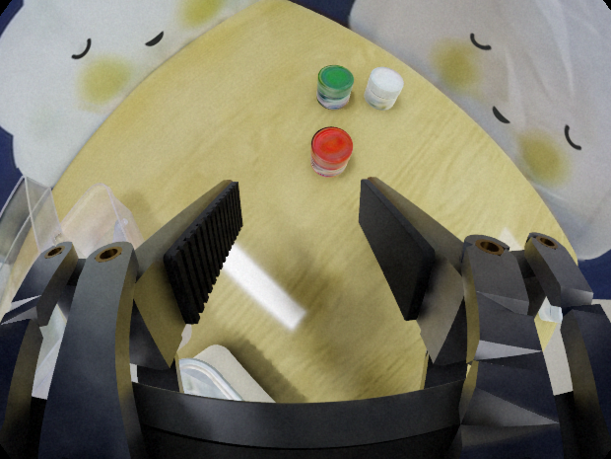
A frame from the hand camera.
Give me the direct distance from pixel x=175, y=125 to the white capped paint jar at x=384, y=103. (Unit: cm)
The distance is about 21.4 cm.
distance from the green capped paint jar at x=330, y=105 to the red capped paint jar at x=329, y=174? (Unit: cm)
7.4 cm
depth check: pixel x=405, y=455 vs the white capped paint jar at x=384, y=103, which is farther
The more distant is the white capped paint jar at x=384, y=103.
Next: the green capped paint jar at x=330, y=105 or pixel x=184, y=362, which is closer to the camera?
Pixel x=184, y=362 is in front.
